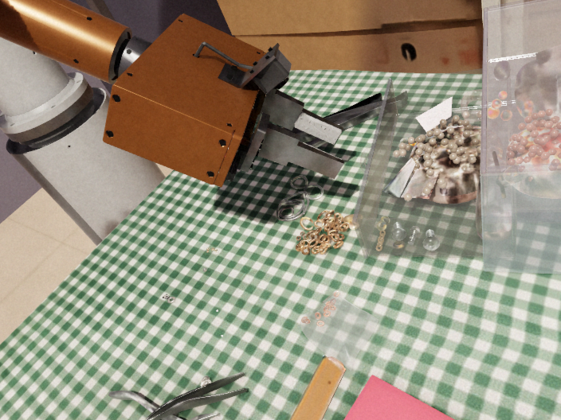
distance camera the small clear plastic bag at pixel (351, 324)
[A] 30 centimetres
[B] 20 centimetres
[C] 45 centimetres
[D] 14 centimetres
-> A
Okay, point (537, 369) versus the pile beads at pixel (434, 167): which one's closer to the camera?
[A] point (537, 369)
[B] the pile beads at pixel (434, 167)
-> A
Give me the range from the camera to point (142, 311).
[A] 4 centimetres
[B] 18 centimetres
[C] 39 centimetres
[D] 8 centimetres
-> C
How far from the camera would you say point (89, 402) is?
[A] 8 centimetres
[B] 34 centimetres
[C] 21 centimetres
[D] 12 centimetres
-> B
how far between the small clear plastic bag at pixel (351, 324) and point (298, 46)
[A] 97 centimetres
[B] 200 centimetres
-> A
